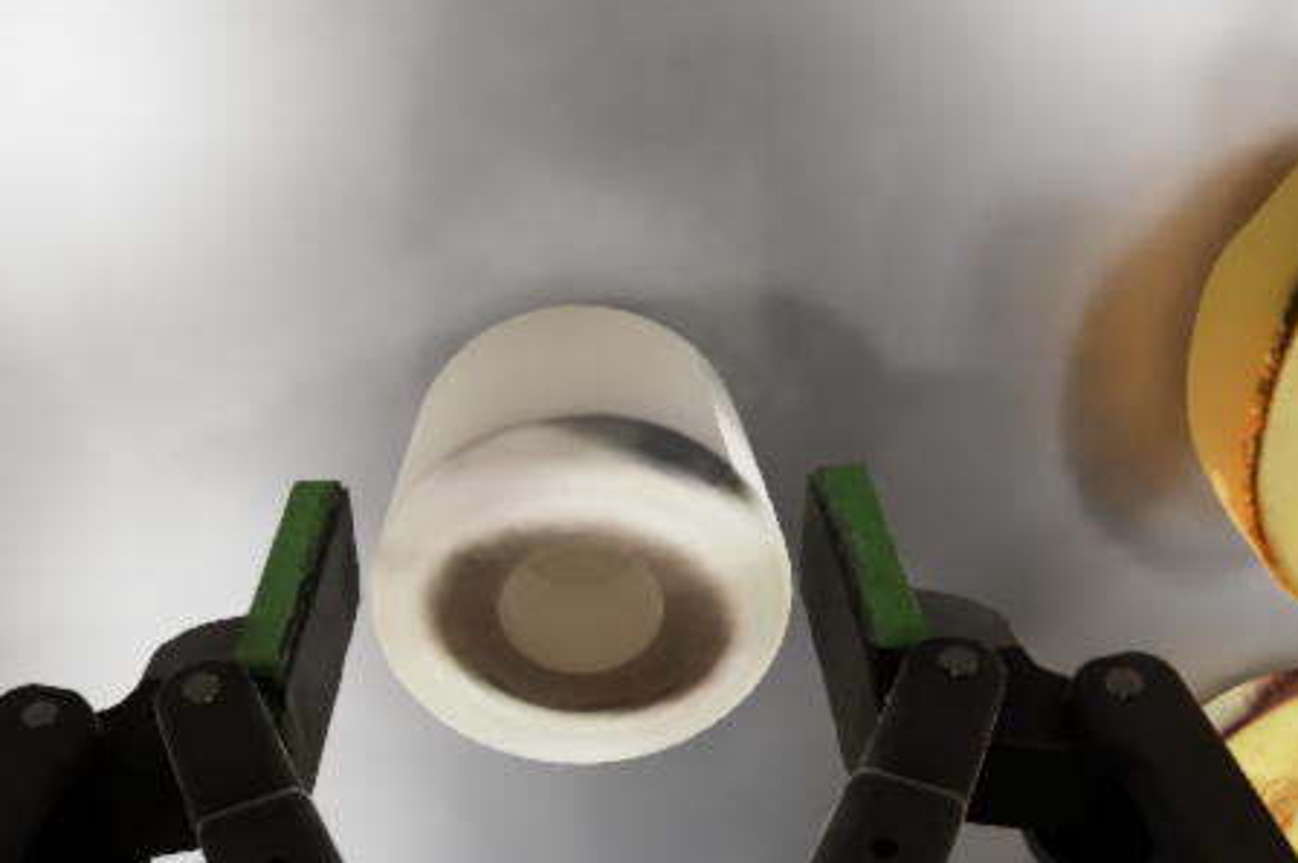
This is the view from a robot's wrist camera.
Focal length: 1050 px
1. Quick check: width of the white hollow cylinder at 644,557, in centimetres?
About 5.5cm.
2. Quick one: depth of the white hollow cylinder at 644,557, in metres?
About 0.134m.
